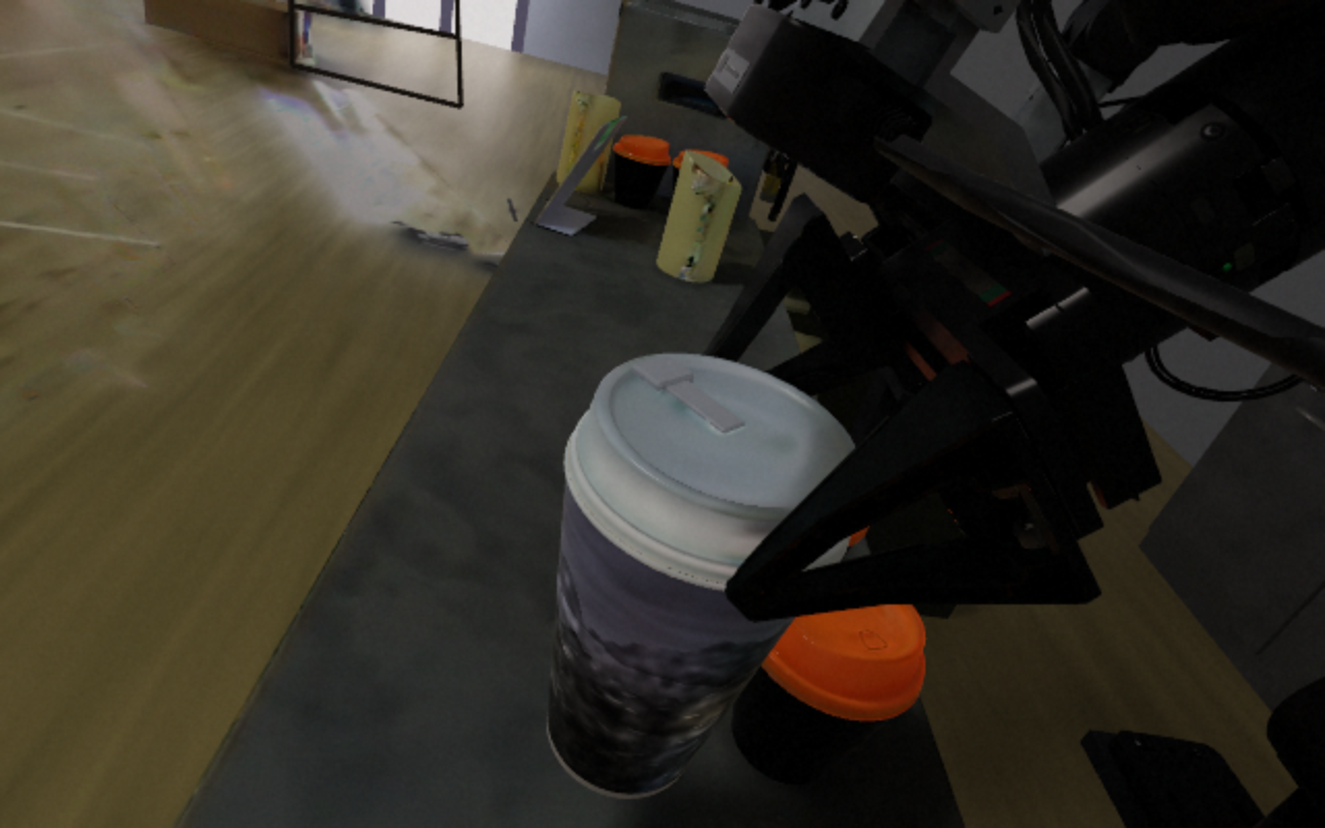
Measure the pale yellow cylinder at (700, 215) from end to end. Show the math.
Actual size ≈ 15.4 cm
Opposite edges: (684, 279), (715, 159)
Apparent size = √((715 − 684)² + (279 − 159)²) = 124 px
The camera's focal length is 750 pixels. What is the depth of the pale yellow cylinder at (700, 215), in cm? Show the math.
Depth = focal length × actual size / apparent size = 750 × 15.4 / 124 = 93.1 cm
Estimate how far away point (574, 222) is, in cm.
102.2
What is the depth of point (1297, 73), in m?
0.165
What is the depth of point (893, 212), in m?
0.220
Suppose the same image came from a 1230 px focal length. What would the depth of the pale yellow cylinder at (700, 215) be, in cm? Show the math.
Depth = focal length × actual size / apparent size = 1230 × 15.4 / 124 = 152.8 cm
